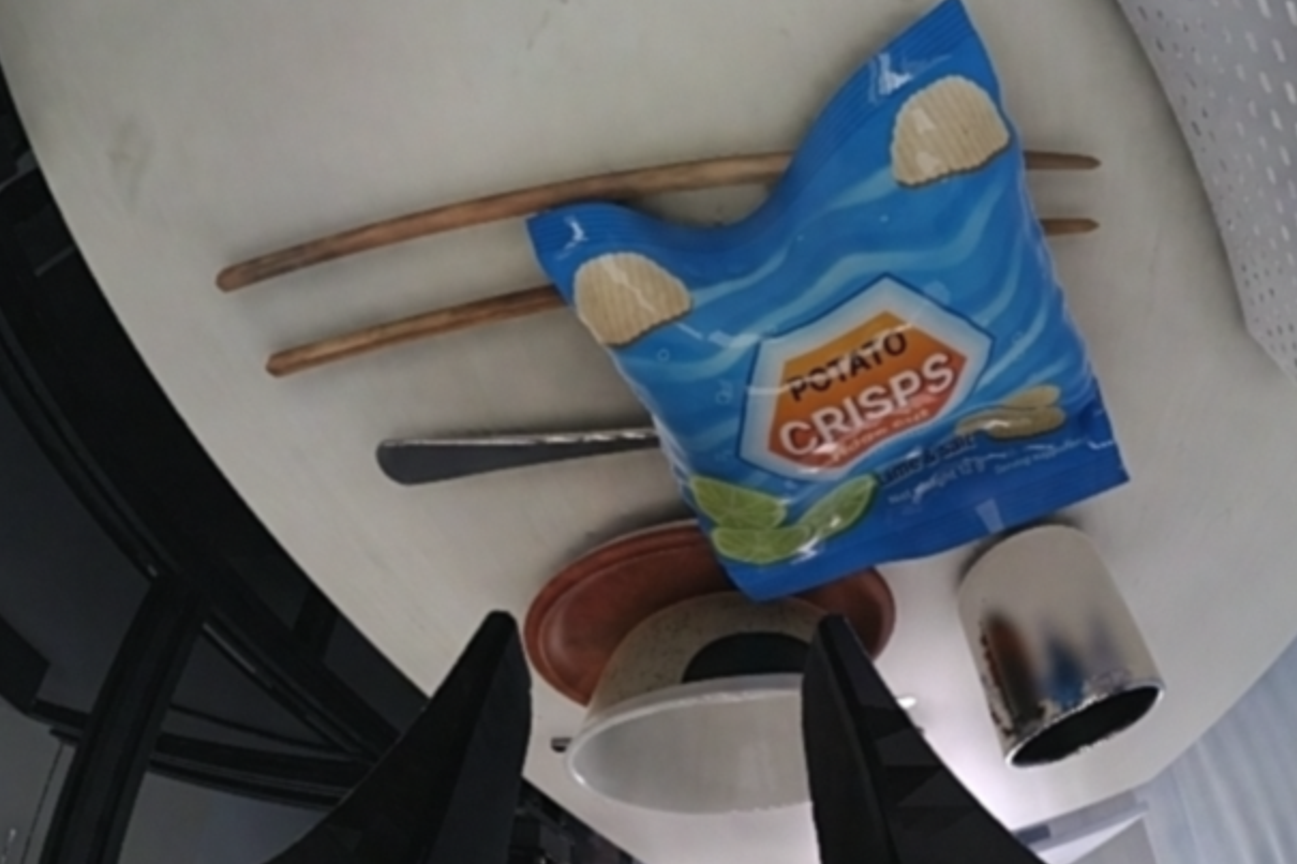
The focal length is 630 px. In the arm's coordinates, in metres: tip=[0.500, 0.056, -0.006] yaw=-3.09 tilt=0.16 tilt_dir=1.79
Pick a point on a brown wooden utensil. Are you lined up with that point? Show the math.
Brown wooden utensil: pixel (620, 185)
Where the gripper would land: (662, 447)
Error right in the image ≈ -0.008 m
Error up in the image ≈ 0.060 m
Image right, in the arm's axes = (cos(yaw), sin(yaw)) = (cos(-3.09), sin(-3.09)) = (-0.999, -0.052)
Image up, in the arm's axes = (-sin(yaw), cos(yaw)) = (0.052, -0.999)
Move = error right × image right + error up × image up = -0.008 × (-0.999, -0.052) + 0.060 × (0.052, -0.999) = (0.011, -0.060) m
Goal = tip + move = (0.500, 0.056) + (0.011, -0.060) = (0.511, -0.004) m
Length of the move = √(0.011² + (-0.060)²) = 0.061 m
Lined up (within 0.02 m)? 0.061 ≥ 0.02, so no
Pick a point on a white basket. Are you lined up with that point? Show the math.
White basket: pixel (1205, 5)
Where the gripper would land: (662, 447)
Error right in the image ≈ 0.107 m
Error up in the image ≈ 0.123 m
Image right, in the arm's axes = (cos(yaw), sin(yaw)) = (cos(-3.09), sin(-3.09)) = (-0.999, -0.052)
Image up, in the arm's axes = (-sin(yaw), cos(yaw)) = (0.052, -0.999)
Move = error right × image right + error up × image up = 0.107 × (-0.999, -0.052) + 0.123 × (0.052, -0.999) = (-0.100, -0.128) m
Goal = tip + move = (0.500, 0.056) + (-0.100, -0.128) = (0.400, -0.072) m
Length of the move = √((-0.100)² + (-0.128)²) = 0.162 m
Lined up (within 0.02 m)? 0.162 ≥ 0.02, so no
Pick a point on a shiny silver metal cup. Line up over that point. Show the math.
Shiny silver metal cup: pixel (1053, 652)
Where the gripper would land: (662, 447)
Error right in the image ≈ 0.132 m
Error up in the image ≈ -0.068 m
Image right, in the arm's axes = (cos(yaw), sin(yaw)) = (cos(-3.09), sin(-3.09)) = (-0.999, -0.052)
Image up, in the arm's axes = (-sin(yaw), cos(yaw)) = (0.052, -0.999)
Move = error right × image right + error up × image up = 0.132 × (-0.999, -0.052) + (-0.068) × (0.052, -0.999) = (-0.135, 0.061) m
Goal = tip + move = (0.500, 0.056) + (-0.135, 0.061) = (0.365, 0.117) m
Length of the move = √((-0.135)² + 0.061²) = 0.148 m
Lined up already (within 0.02 m)? 0.148 ≥ 0.02, so no
